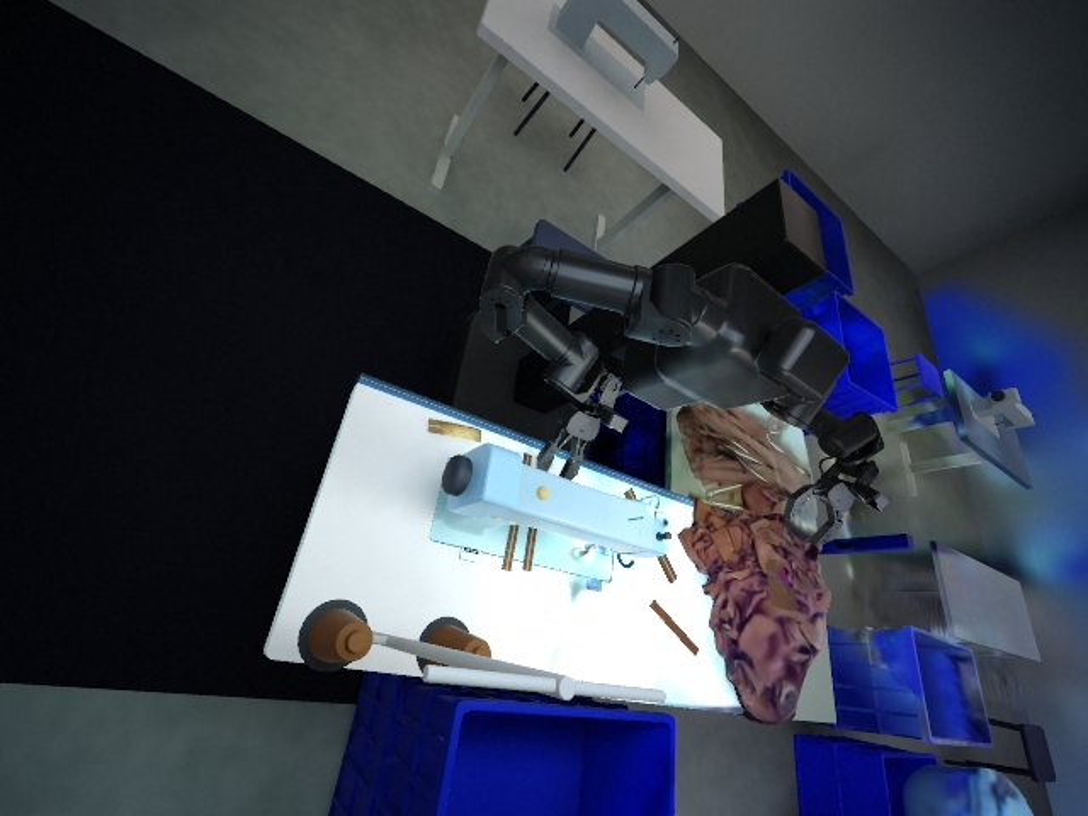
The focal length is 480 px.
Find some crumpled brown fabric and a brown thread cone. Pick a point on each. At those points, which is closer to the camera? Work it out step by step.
Crumpled brown fabric: at (779, 636), depth ≈ 130.7 cm
Brown thread cone: at (330, 646), depth ≈ 55.8 cm
Depths: 55.8 < 130.7
Closer to the camera: brown thread cone
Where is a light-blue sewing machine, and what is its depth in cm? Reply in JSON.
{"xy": [480, 522], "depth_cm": 95.9}
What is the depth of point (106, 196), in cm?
146.9
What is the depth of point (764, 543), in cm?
140.8
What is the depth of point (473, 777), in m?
1.251
